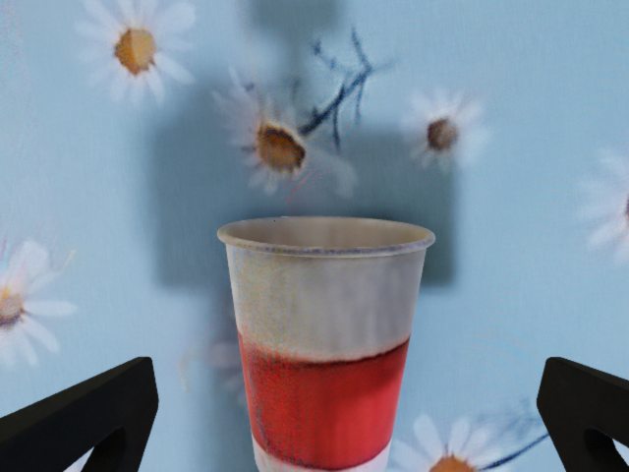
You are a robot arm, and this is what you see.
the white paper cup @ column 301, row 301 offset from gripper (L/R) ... Left: 12 mm.
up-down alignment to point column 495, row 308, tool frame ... Down: 32 mm.
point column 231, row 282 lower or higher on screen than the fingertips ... Higher.
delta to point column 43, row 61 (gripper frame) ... Left: 133 mm, up: 80 mm, forward: 117 mm.
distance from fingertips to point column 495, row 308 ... 123 mm.
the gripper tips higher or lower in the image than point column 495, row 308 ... Lower.
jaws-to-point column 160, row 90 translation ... Left: 79 mm, up: 67 mm, forward: 114 mm.
